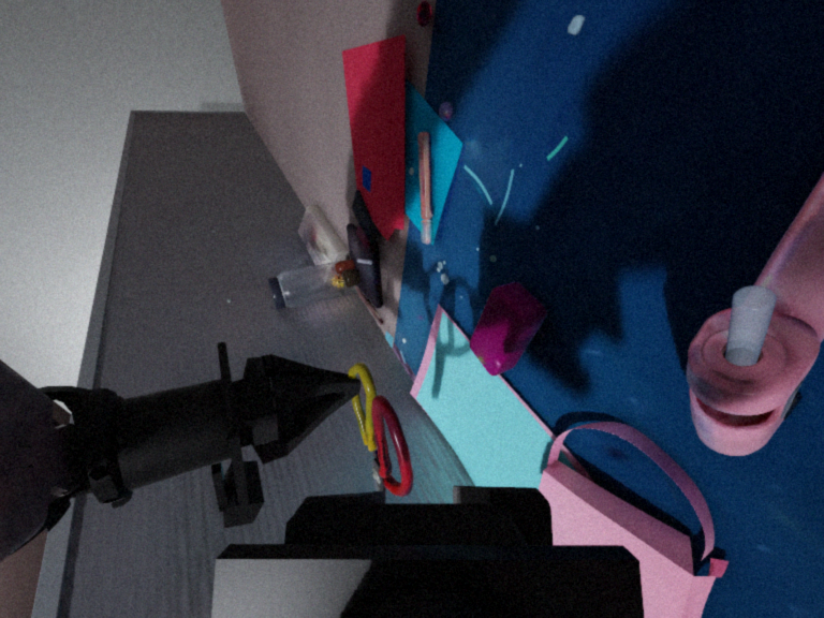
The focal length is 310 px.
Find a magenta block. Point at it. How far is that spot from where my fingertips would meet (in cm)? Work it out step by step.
Where the fingertips would meet: pixel (418, 501), depth ~ 17.1 cm
Magenta block: pixel (510, 307), depth ~ 26.0 cm
Ahead = object depth - fingertip depth = 26.0 - 17.1 = 8.9 cm
Right of the fingertips ~ 7.9 cm
Down from the fingertips ~ -10.8 cm
Straight-line distance = sqrt(ahead**2 + right**2 + down**2) = sqrt(8.9**2 + 7.9**2 + (-10.8)**2) = 16.1 cm
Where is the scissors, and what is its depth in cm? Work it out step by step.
Position in the image: (379, 405)
Opposite edges: (363, 362), (399, 496)
Span in pixels = sqrt((399 - 363)**2 + (496 - 362)**2) = 139 px
Real span ~ 9.9 cm
Depth = focal length * real span / span in pixels = 310 * 9.9 / 139 = 22.1 cm
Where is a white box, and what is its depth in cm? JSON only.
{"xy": [311, 232], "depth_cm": 79.1}
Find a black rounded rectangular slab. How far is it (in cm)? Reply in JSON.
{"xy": [372, 283], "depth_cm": 58.7}
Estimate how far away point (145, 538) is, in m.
0.370
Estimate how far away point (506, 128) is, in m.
0.252
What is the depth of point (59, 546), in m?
0.352
